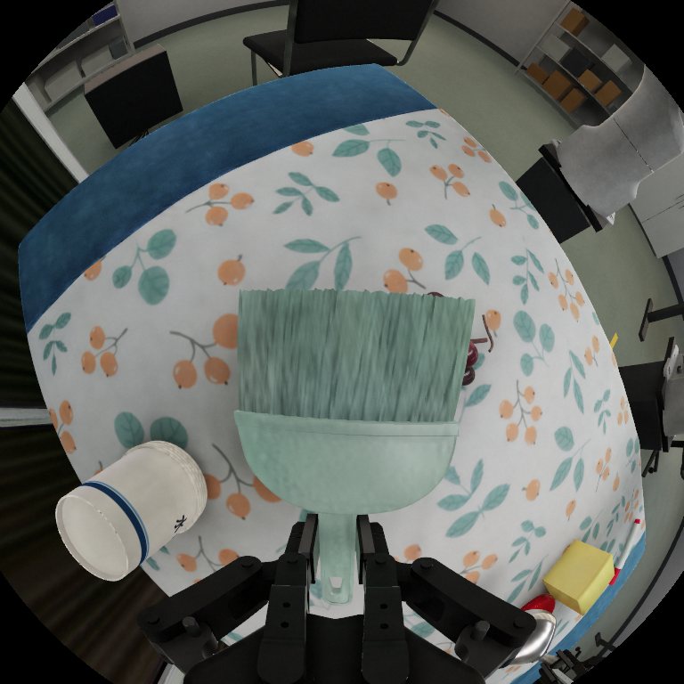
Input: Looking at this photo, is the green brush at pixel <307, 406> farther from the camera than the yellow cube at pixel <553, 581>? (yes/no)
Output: no
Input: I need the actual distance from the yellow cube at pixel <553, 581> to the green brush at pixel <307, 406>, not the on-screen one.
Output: about 39.1 cm
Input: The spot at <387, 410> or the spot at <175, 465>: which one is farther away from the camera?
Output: the spot at <175, 465>
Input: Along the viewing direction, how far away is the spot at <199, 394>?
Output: about 18.9 cm
